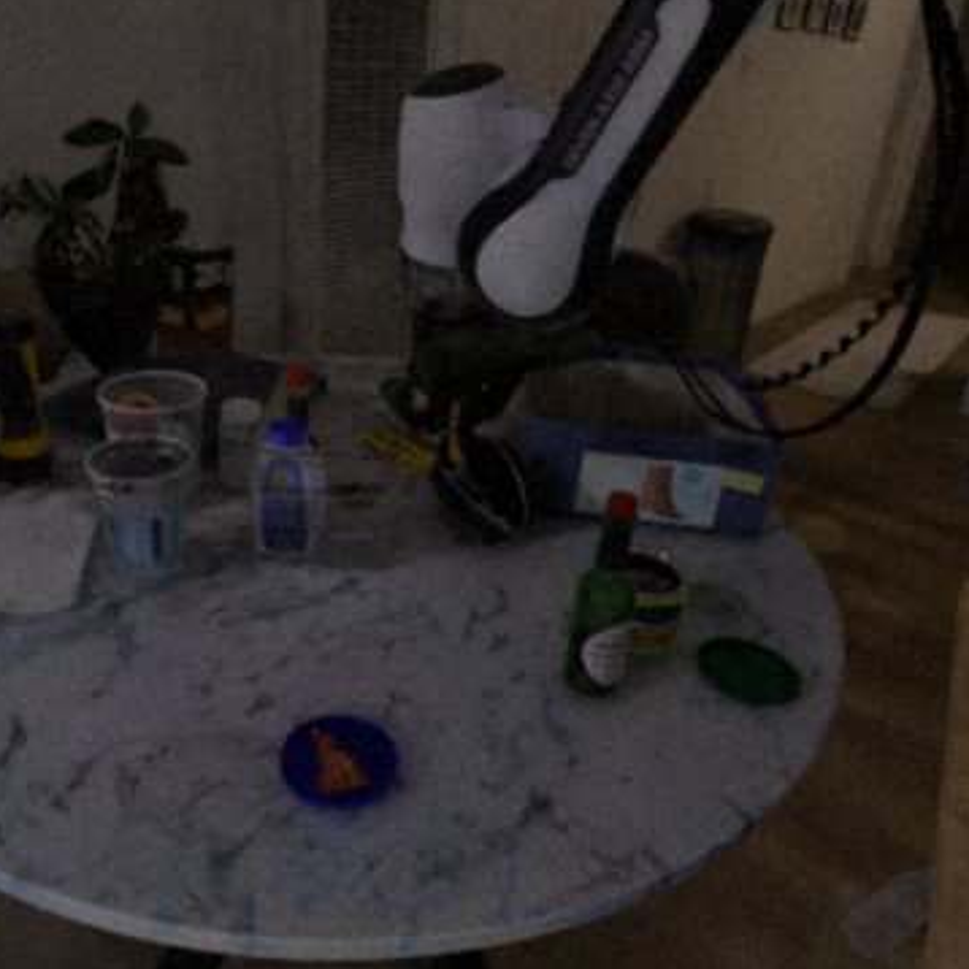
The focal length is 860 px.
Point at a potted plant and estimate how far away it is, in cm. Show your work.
Pixel: (77, 293)
Opposite edges: (38, 272), (181, 208)
Size in the image = √((181 - 38)² + (272 - 208)²) = 157 px
True size ≈ 25.4 cm
Depth = focal length × true size / size in the image = 860 × 25.4 / 157 = 139.1 cm
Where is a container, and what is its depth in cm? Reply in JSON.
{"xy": [131, 472], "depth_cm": 78.0}
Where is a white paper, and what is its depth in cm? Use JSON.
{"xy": [23, 572], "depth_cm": 84.1}
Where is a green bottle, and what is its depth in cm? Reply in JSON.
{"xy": [602, 588], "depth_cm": 68.4}
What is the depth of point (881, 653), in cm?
194.4
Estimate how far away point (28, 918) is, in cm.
128.7
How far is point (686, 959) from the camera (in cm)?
126.8
